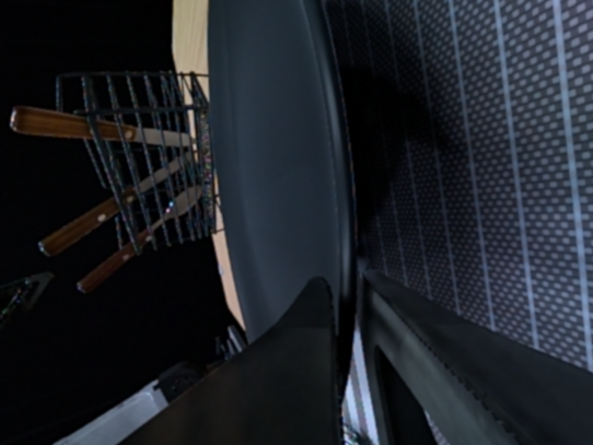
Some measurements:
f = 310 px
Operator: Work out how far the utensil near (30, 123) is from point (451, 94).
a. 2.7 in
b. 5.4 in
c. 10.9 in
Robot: c
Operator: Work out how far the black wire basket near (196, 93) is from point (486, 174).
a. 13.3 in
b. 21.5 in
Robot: a
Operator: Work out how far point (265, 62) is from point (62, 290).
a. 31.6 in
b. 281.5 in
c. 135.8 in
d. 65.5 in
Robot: d
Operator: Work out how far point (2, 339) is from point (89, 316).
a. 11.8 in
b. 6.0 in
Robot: a
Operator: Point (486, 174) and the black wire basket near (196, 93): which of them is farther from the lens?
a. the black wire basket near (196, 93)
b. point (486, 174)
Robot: a
